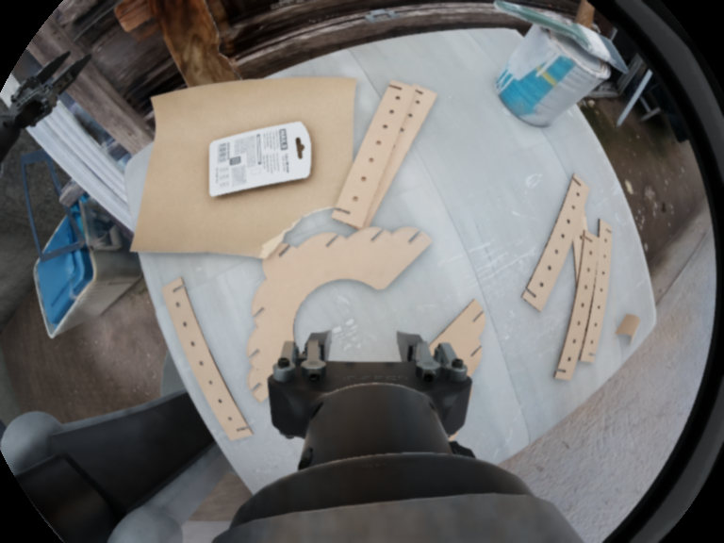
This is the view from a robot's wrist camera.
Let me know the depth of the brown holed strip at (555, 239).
284 mm
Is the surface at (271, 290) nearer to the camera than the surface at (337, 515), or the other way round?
The surface at (337, 515)
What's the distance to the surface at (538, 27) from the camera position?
175 mm
